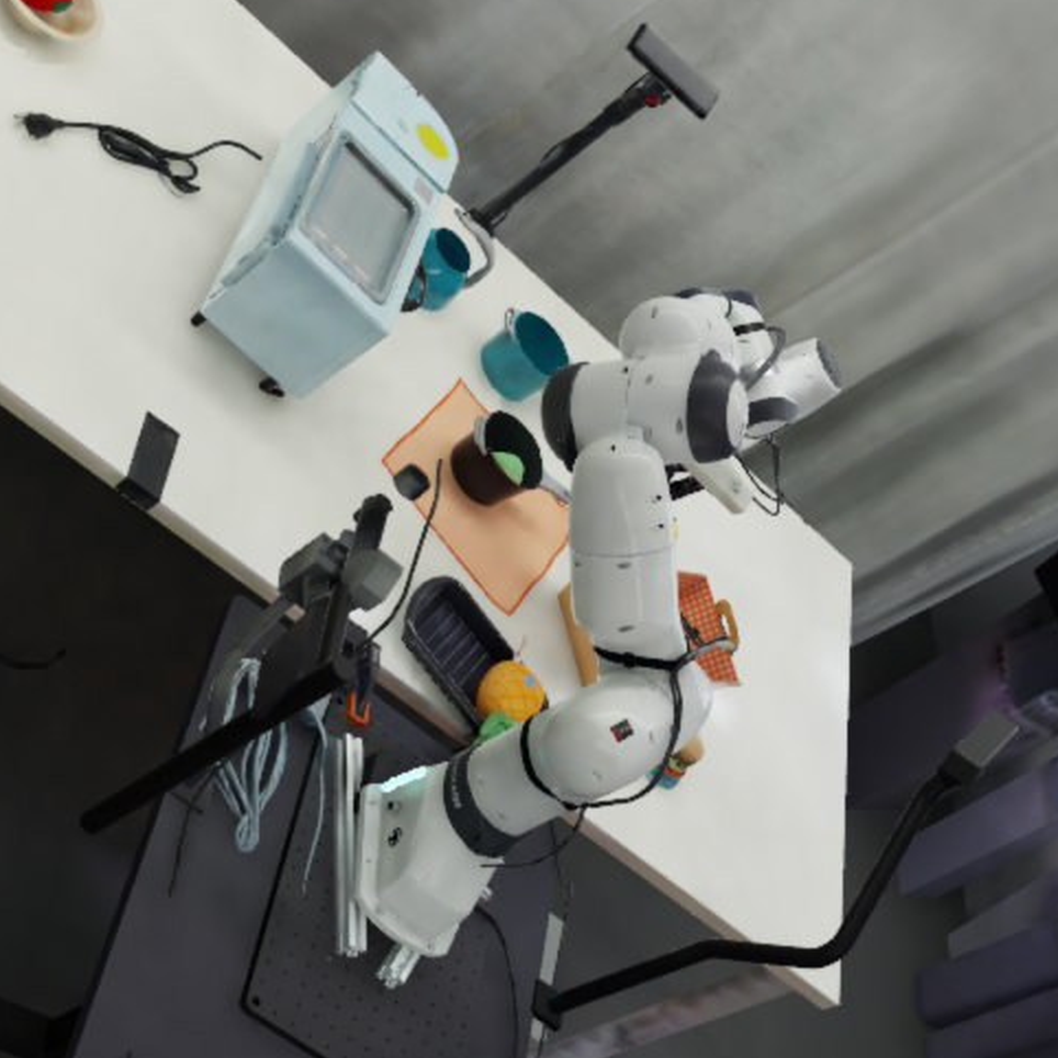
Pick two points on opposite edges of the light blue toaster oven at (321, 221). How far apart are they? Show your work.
Physical span: about 23.9 cm
Edges: (259, 189), (425, 276)
Span in pixels = sqrt((425 - 259)^2 + (276 - 189)^2) = 187 px
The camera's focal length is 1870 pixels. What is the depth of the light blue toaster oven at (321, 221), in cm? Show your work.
Distance = focal length * physical span / span in pixels = 1870 * 23.9 / 187 = 239.0 cm
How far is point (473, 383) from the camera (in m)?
2.728
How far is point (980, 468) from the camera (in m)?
3.259
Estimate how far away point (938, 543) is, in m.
3.461
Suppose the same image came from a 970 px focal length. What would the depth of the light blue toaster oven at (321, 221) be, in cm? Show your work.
Distance = focal length * physical span / span in pixels = 970 * 23.9 / 187 = 124.0 cm
